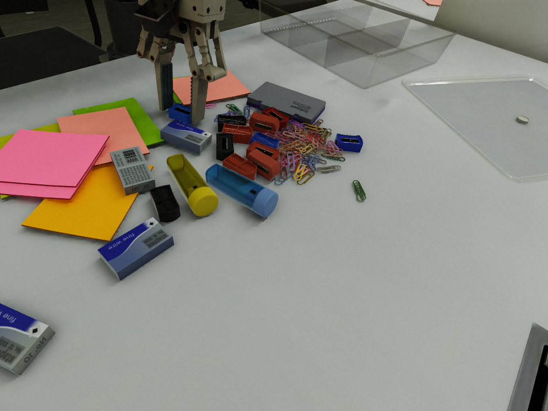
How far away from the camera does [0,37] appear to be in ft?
4.064

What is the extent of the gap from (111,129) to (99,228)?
0.146 m

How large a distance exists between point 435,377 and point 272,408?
11.8 cm

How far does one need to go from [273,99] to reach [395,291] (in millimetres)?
294

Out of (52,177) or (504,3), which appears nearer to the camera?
(52,177)

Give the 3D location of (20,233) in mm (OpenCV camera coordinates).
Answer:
(-216, 24, 261)

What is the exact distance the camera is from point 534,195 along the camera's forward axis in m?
0.381

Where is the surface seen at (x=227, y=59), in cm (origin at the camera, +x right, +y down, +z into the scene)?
(-8.1, -25.0, 54.0)

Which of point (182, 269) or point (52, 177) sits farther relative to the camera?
point (52, 177)

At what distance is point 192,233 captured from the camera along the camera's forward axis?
283 millimetres

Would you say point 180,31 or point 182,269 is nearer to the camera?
point 182,269

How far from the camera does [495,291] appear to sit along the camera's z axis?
0.282 meters

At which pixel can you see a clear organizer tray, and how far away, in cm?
(362, 44), 58.1 cm

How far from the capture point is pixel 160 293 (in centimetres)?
24.2

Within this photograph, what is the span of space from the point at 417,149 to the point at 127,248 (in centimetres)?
36.3

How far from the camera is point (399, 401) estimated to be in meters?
0.213

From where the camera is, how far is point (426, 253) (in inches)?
11.86

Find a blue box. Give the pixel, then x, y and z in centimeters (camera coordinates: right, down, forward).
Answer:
(132,251), at (-11.4, 3.7, 24.8)

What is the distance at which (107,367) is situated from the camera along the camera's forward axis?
20.3cm
